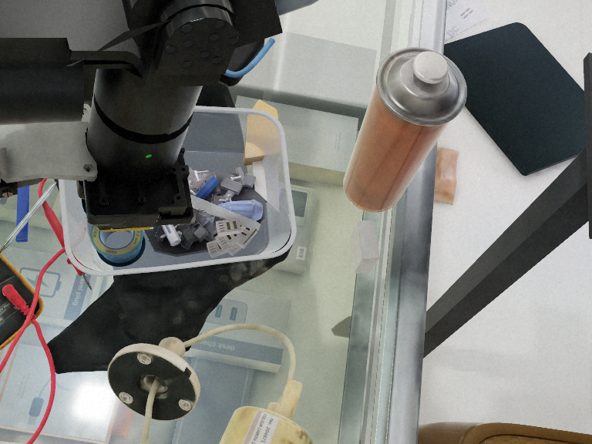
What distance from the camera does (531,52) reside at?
5.777ft

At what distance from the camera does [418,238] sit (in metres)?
0.628

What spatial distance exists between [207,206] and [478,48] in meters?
1.340

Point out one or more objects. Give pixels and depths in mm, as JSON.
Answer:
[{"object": "silver domed lid", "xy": [435, 82], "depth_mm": 477}, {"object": "orange-red cylindrical container", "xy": [380, 176], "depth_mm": 566}, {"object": "small pale block", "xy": [361, 238], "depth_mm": 582}]

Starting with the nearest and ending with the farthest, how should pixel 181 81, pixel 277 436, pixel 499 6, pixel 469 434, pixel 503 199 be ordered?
pixel 181 81, pixel 277 436, pixel 469 434, pixel 503 199, pixel 499 6

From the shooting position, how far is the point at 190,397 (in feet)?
1.675

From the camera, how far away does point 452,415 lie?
1.382m

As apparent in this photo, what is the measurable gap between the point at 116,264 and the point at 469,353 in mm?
1025

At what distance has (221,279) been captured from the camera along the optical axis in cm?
58.0

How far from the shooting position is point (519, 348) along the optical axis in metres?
1.457

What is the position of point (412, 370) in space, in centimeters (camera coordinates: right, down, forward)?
(9.5, 12.2, 57.9)

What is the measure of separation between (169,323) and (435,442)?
0.580 meters

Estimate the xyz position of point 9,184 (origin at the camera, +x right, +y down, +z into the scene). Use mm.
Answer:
(-169, -22, 416)

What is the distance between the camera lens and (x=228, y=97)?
647 mm

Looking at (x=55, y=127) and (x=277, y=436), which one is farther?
(x=277, y=436)

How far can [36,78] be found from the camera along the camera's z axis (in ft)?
1.077

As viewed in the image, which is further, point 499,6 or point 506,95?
point 499,6

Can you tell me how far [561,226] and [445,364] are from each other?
669 mm
